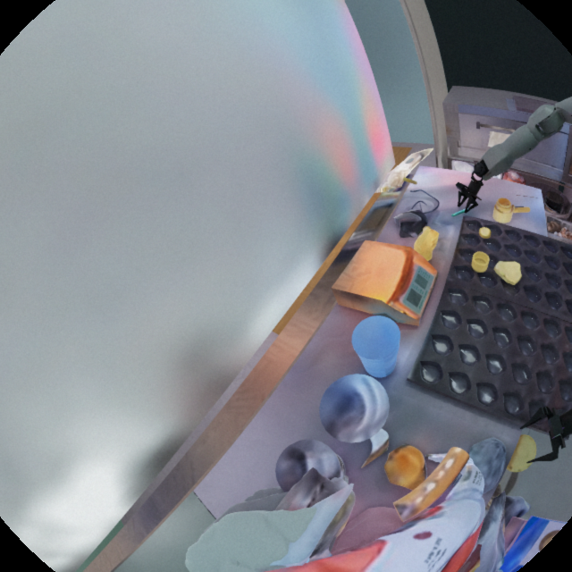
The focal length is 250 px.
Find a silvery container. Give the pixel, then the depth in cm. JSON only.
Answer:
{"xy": [349, 420], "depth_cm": 55.8}

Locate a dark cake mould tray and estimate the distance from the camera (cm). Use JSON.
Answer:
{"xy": [539, 279], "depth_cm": 61.6}

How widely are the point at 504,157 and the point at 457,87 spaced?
175.1 centimetres

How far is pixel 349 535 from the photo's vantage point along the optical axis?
0.378 metres

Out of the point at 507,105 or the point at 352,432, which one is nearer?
the point at 352,432

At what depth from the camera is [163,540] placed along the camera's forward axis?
54.7 centimetres

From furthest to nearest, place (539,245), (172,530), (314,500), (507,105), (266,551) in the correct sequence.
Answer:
1. (507,105)
2. (539,245)
3. (172,530)
4. (314,500)
5. (266,551)

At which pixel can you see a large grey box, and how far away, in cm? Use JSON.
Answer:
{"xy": [470, 96], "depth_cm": 125.7}

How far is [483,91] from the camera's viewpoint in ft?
4.144

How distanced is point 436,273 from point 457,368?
37.4 centimetres

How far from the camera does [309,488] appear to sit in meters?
0.404

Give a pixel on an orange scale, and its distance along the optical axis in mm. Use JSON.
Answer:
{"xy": [364, 283], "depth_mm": 846}

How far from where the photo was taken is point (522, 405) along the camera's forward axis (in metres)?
0.442

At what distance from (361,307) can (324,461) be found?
546 millimetres

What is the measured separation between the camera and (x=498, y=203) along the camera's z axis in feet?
2.677

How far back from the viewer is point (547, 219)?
1214mm

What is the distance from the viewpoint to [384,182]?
1281mm

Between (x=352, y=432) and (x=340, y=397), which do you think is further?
(x=340, y=397)

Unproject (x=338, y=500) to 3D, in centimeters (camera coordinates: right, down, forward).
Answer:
(9.3, 38.2, 33.2)

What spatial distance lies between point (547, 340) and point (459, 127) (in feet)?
5.645

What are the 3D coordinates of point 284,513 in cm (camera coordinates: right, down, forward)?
(-0.3, 45.4, 36.2)
